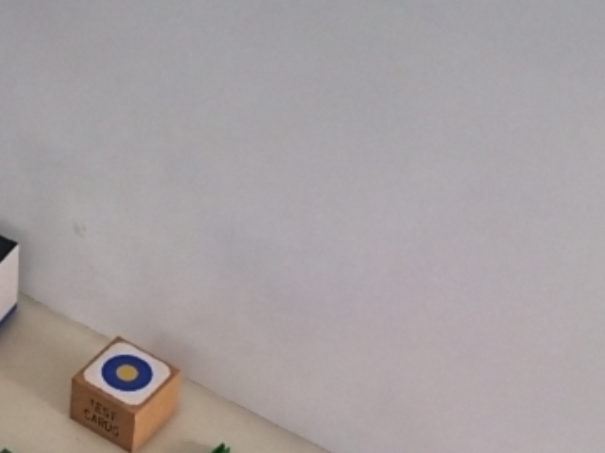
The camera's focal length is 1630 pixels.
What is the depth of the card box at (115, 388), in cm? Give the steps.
Actual span: about 18.6 cm
Opposite edges: (81, 368), (166, 418)
Span in the image = sqrt((166 - 81)^2 + (418 - 368)^2) = 99 px
Depth = focal length * actual span / span in the image = 1630 * 18.6 / 99 = 306.2 cm
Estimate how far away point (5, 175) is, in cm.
299.3
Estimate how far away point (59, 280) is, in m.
3.09
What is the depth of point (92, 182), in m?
2.87
